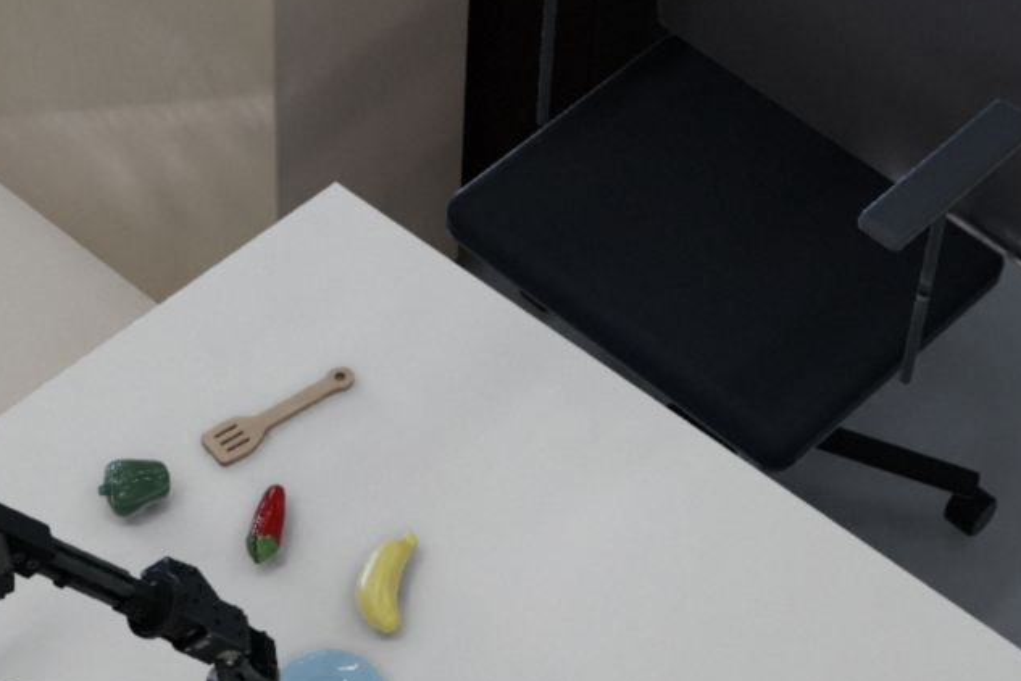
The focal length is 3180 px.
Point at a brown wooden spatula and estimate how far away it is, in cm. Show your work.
Pixel: (225, 442)
Endpoints: (208, 452), (354, 379)
Apparent size = √((354 − 208)² + (452 − 379)²) = 163 px
Physical size ≈ 14.5 cm
Distance from the camera = focal length × physical size ÷ apparent size = 3180 × 14.5 ÷ 163 = 282.9 cm
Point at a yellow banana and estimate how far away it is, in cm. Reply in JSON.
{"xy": [381, 560], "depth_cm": 257.5}
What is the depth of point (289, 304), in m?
2.789
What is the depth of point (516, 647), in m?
2.564
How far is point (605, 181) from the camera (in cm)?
331.5
